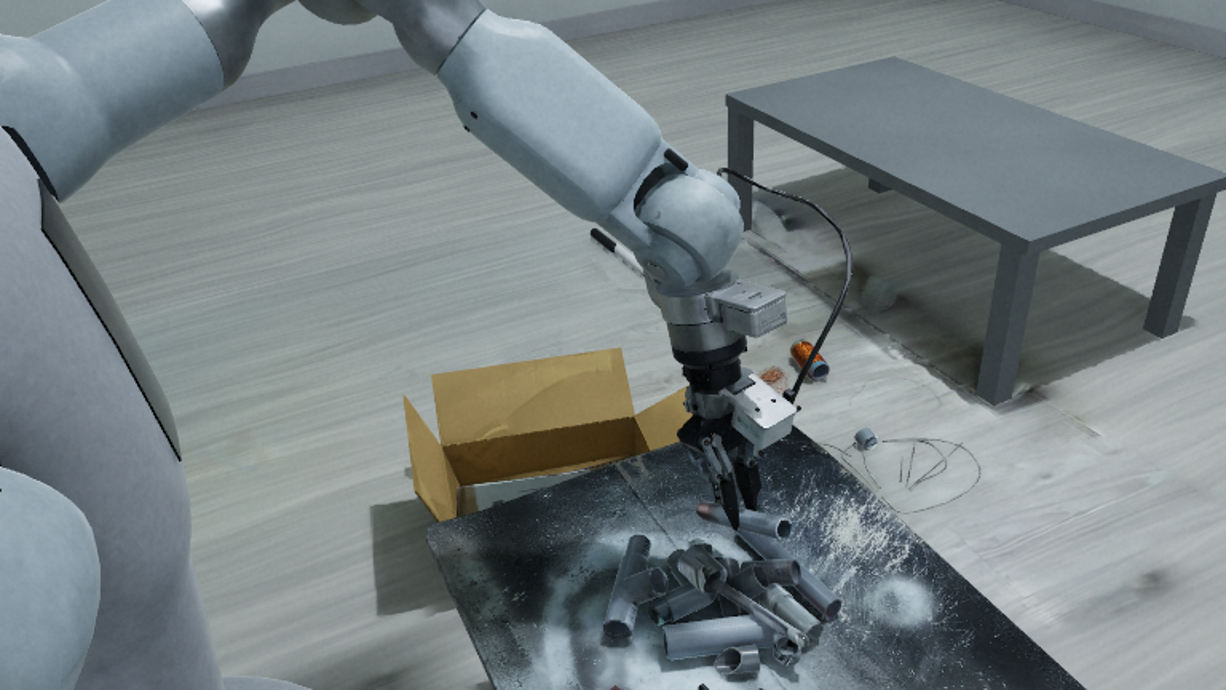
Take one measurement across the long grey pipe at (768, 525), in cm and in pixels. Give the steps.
Physical span ≈ 5.3 cm
Edge pixels: (739, 519), (791, 530)
Apparent span = √((791 - 739)² + (530 - 519)²) = 53 px
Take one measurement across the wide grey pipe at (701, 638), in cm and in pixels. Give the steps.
Physical span ≈ 9.9 cm
Edge pixels: (664, 643), (772, 629)
Apparent span = √((772 - 664)² + (643 - 629)²) = 109 px
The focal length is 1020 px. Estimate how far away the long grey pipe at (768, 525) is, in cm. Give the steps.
Depth = focal length · physical span / apparent span = 1020 · 5.3 / 53 = 102.0 cm
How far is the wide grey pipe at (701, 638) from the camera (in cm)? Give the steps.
Depth = focal length · physical span / apparent span = 1020 · 9.9 / 109 = 92.6 cm
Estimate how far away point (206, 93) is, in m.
0.727
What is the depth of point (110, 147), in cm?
68.4
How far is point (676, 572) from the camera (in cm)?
99.9
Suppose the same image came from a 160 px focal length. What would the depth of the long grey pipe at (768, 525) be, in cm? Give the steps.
Depth = focal length · physical span / apparent span = 160 · 5.3 / 53 = 16.0 cm
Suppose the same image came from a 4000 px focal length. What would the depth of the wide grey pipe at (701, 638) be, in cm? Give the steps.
Depth = focal length · physical span / apparent span = 4000 · 9.9 / 109 = 363.3 cm
